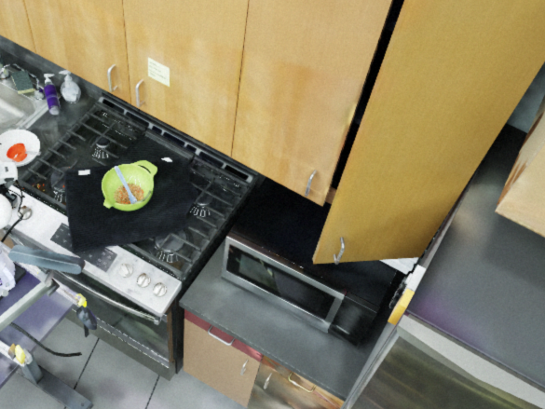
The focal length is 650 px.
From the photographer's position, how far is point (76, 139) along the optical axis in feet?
8.703

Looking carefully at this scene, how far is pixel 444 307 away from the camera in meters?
1.473

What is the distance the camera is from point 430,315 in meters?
1.457

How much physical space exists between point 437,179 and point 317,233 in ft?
2.173

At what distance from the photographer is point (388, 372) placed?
1.535m

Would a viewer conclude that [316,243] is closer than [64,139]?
Yes

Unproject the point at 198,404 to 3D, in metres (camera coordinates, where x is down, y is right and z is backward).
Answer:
(0.937, -0.344, -3.010)

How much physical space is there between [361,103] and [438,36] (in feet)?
1.794

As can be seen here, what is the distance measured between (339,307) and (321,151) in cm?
58.9

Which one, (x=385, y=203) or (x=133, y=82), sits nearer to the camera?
(x=385, y=203)

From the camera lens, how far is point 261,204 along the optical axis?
2.259 meters

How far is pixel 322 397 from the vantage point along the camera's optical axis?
239.7 centimetres

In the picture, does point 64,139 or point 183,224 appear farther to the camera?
point 64,139

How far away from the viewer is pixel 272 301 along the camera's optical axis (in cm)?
235.8

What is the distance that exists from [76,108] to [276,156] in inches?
47.31

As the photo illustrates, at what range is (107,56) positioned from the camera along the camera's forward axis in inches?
81.29

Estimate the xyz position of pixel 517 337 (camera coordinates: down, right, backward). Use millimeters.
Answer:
(301, 554, -1448)
